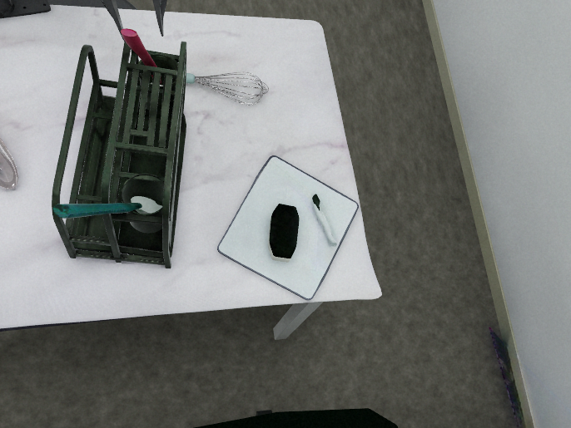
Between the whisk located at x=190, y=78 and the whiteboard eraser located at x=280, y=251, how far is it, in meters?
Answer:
approximately 0.44 meters
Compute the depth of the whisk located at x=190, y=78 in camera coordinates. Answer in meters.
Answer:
approximately 1.16 meters
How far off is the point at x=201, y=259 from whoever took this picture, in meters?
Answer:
approximately 1.02 meters
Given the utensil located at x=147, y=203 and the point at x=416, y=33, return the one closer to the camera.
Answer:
the utensil located at x=147, y=203
